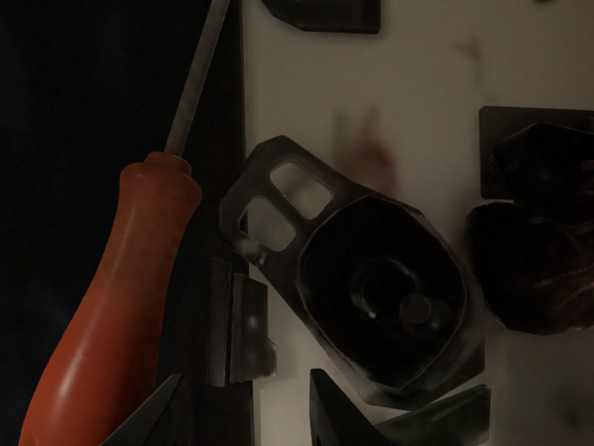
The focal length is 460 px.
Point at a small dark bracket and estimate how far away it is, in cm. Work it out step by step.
Location: (253, 332)
Edge pixels: (253, 278), (253, 380)
Span in pixels = 380 - 278 = 102 px
Actual span: about 3.0 cm
Depth = focal length * actual span / span in pixels = 460 * 3.0 / 102 = 13.5 cm
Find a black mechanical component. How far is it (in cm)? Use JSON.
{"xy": [382, 267], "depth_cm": 12.5}
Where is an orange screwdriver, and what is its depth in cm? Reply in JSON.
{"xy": [106, 355], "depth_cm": 11.3}
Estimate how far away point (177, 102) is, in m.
0.148
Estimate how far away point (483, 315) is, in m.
0.141
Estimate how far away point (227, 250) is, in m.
0.144
